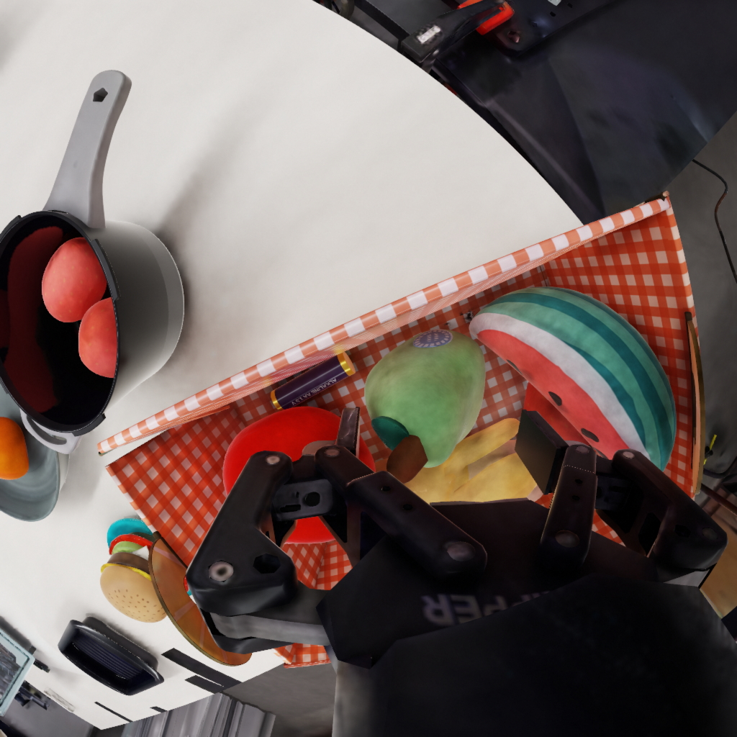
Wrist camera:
The distance from the camera to the black baking tray at pixel x=86, y=638 is 35.4 centimetres.
In this image, the depth of the toy burger top bun at pixel x=123, y=580 is roughly 21.3 centimetres.
When the battery at pixel x=302, y=383 and the green plush toy at pixel x=446, y=390 are compared by camera distance, the farther is the battery.
Seen from the camera, the surface at x=665, y=482 lies at a depth of 9.2 centimetres.
